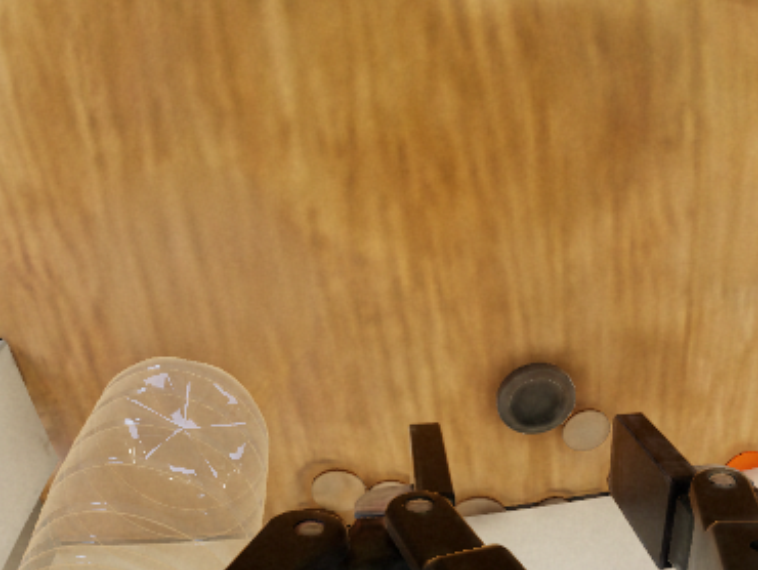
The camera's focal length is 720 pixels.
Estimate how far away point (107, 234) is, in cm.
21.2
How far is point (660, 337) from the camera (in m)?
0.237
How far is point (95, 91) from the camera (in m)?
0.191
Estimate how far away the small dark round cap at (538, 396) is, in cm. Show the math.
Real size ≈ 2.7 cm
Edges: (500, 416), (571, 380)
Apparent size = √((571 − 500)² + (416 − 380)²) = 80 px
Depth = focal length × real size ÷ apparent size = 720 × 2.7 ÷ 80 = 24.3 cm
